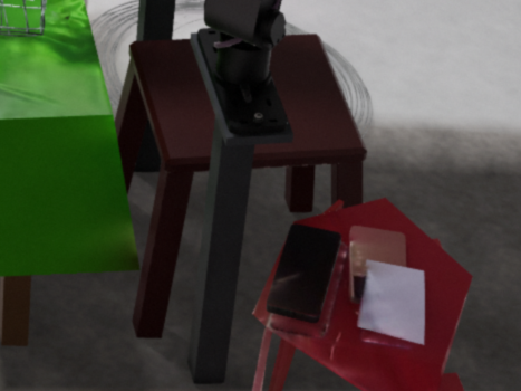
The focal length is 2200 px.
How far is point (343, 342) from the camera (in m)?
2.52
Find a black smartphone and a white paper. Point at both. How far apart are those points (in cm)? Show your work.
Black smartphone: at (307, 254), depth ~ 261.4 cm
White paper: at (397, 299), depth ~ 257.0 cm
Gap across the image ~ 11.9 cm
Depth gap = 261.4 - 257.0 = 4.4 cm
Straight-line distance = sqrt(gap across the image**2 + depth gap**2) = sqrt(11.9**2 + 4.4**2) = 12.7 cm
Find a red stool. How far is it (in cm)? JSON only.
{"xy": [369, 360], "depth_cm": 250.8}
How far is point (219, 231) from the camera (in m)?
2.75
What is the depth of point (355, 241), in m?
2.64
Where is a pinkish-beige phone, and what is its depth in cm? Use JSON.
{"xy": [366, 249], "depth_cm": 263.6}
